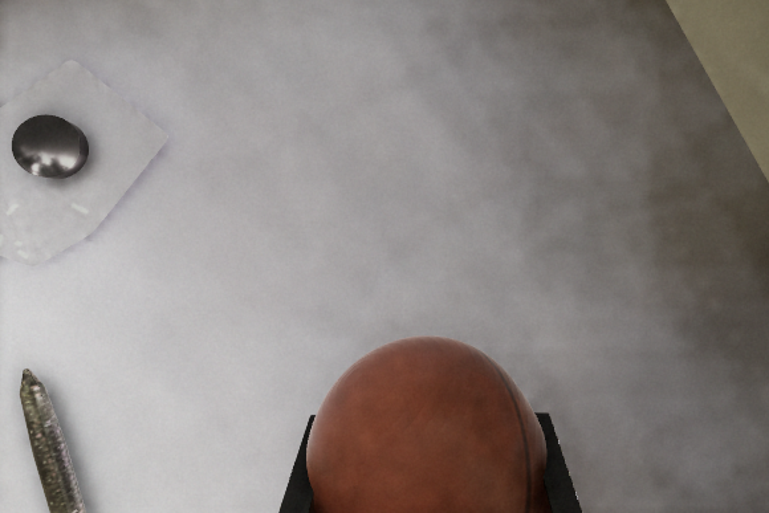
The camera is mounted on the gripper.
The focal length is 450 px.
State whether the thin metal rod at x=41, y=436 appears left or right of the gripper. left
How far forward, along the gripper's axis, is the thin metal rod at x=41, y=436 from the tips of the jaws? approx. 0.020m
